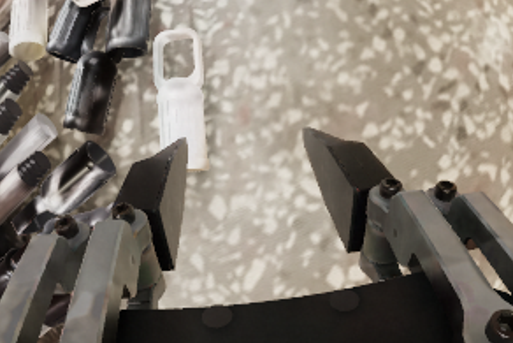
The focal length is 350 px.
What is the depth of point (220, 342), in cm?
4.3
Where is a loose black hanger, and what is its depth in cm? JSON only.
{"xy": [90, 116], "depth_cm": 19.4}
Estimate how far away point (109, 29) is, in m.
0.199
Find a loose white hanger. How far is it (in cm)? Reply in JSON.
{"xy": [178, 97], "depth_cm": 18.6}
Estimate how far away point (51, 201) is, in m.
0.187
